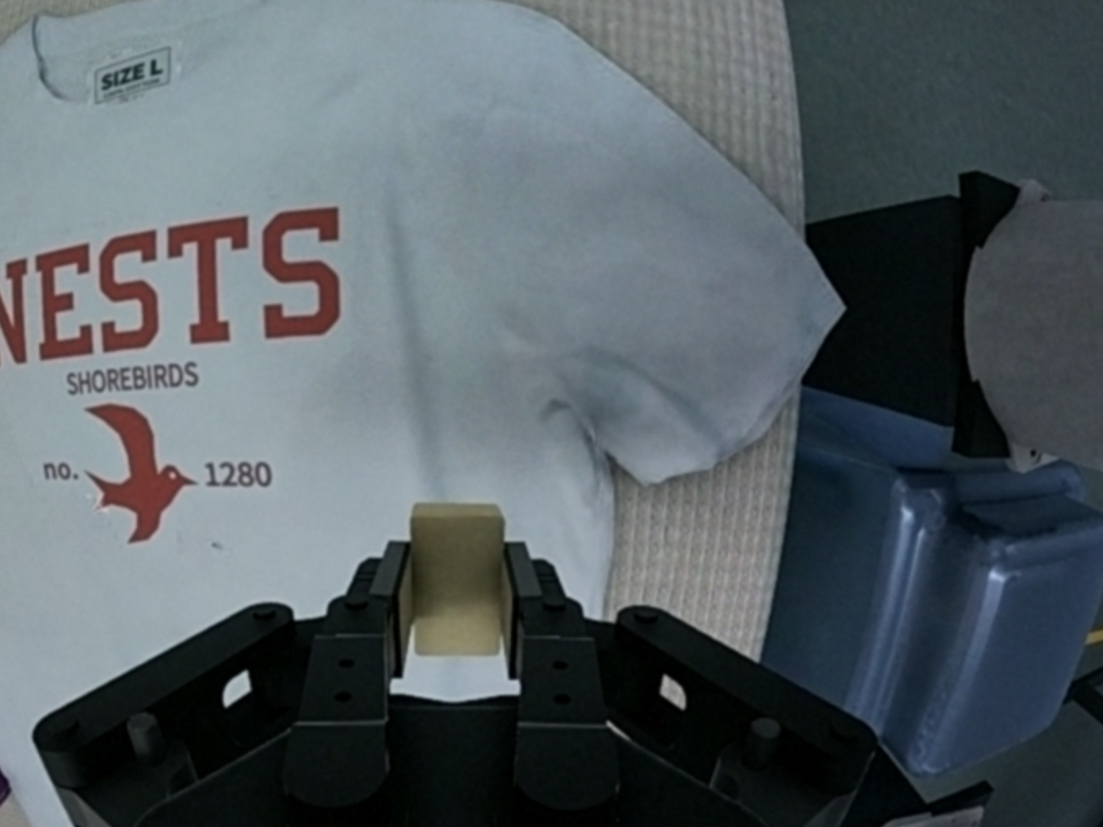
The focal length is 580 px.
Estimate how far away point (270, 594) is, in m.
0.291
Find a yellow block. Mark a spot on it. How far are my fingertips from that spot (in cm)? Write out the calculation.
Where the fingertips would meet: at (456, 583), depth ≈ 15.5 cm
Yellow block: at (470, 558), depth ≈ 15.0 cm
Ahead = object depth − fingertip depth = 15.0 − 15.5 = -0.5 cm
Right of the fingertips ≈ 0.4 cm
Down from the fingertips ≈ -0.8 cm
Distance = √(ahead² + right² + down²) = √((-0.5)² + 0.4² + (-0.8)²) = 1.0 cm
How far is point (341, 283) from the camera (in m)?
0.247
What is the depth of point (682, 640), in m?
0.102
